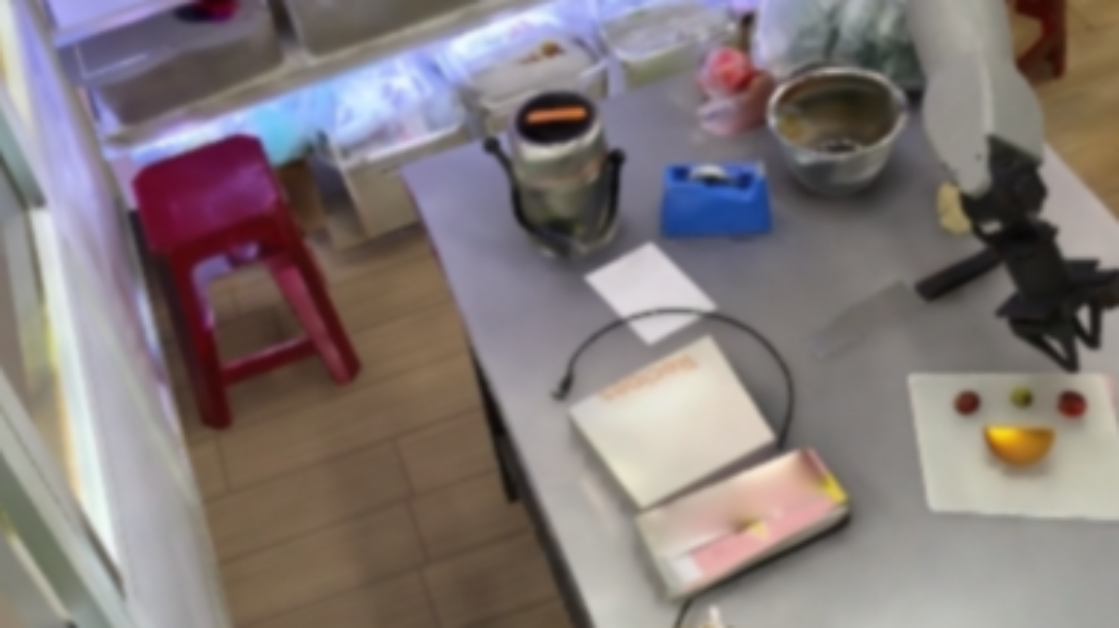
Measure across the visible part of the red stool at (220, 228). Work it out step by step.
True span ≈ 46.3 cm
Opposite edges: (191, 149), (272, 370)
Span in the image = √((272 − 191)² + (370 − 149)²) = 235 px
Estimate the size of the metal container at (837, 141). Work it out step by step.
True span ≈ 17.3 cm
Opposite edges: (785, 154), (905, 94)
Span in the image = √((905 − 785)² + (154 − 94)²) = 134 px
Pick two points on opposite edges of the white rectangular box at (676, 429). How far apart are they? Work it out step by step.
True span ≈ 19.8 cm
Opposite edges: (600, 469), (747, 393)
Span in the image = √((747 − 600)² + (469 − 393)²) = 165 px
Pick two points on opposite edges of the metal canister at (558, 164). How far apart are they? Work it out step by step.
True span ≈ 22.1 cm
Opposite edges: (526, 99), (600, 247)
Span in the image = √((600 − 526)² + (247 − 99)²) = 165 px
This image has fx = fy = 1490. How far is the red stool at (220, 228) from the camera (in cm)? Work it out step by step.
Distance = focal length × true span ÷ span in the image = 1490 × 46.3 ÷ 235 = 293.6 cm
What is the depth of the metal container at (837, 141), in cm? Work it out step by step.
Distance = focal length × true span ÷ span in the image = 1490 × 17.3 ÷ 134 = 192.4 cm
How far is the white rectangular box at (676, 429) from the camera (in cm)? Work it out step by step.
Distance = focal length × true span ÷ span in the image = 1490 × 19.8 ÷ 165 = 178.8 cm
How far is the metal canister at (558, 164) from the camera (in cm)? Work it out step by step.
Distance = focal length × true span ÷ span in the image = 1490 × 22.1 ÷ 165 = 199.6 cm
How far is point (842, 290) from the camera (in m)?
1.889
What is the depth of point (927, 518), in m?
1.641
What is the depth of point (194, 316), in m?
2.831
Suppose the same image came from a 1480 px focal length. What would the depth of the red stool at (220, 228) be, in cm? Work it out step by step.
Distance = focal length × true span ÷ span in the image = 1480 × 46.3 ÷ 235 = 291.6 cm
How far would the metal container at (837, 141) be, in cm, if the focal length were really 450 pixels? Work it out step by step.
Distance = focal length × true span ÷ span in the image = 450 × 17.3 ÷ 134 = 58.1 cm
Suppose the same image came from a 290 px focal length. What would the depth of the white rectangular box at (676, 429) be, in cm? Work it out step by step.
Distance = focal length × true span ÷ span in the image = 290 × 19.8 ÷ 165 = 34.8 cm
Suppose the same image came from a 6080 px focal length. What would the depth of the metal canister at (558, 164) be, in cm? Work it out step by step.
Distance = focal length × true span ÷ span in the image = 6080 × 22.1 ÷ 165 = 814.4 cm
